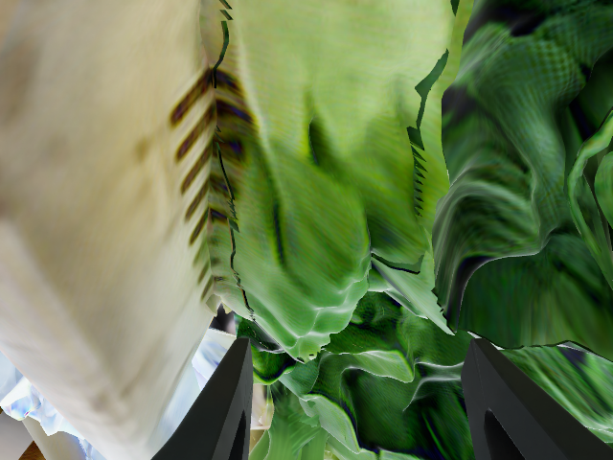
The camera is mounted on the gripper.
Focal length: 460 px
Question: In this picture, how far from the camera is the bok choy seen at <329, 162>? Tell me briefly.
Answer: 132 mm from the camera.

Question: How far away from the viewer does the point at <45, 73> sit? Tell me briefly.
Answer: 60 mm, roughly.

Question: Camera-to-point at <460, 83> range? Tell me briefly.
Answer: It's 120 mm away.

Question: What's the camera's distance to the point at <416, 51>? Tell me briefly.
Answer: Around 102 mm.

